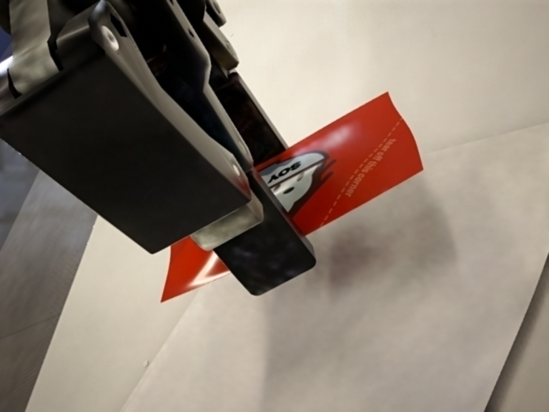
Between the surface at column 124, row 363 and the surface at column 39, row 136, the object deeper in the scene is the surface at column 124, row 363.
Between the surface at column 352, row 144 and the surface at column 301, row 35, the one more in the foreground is the surface at column 352, row 144.
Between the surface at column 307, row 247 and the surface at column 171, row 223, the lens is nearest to the surface at column 171, row 223.
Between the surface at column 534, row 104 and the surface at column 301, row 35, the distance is 164 mm.
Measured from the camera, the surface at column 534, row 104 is 271 mm away.
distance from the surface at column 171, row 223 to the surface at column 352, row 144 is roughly 82 mm
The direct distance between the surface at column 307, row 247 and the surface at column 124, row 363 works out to 98 mm.
